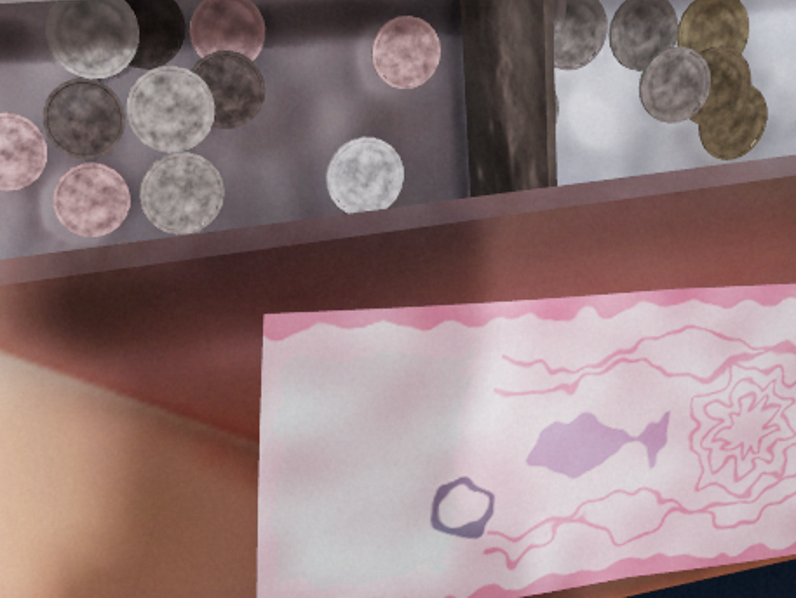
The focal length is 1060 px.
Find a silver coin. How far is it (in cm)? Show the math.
Position in the image: (176, 124)
Endpoints: (127, 109), (214, 109)
Span in the image = 214 - 127 = 87 px
Physical span ≈ 2.3 cm
Depth = focal length · physical span / span in the image = 1060 · 2.3 / 87 = 28.0 cm
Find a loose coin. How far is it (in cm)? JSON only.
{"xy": [716, 21], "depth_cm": 32.9}
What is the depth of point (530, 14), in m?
0.264
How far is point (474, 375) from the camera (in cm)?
19.5
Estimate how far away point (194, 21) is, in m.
0.280
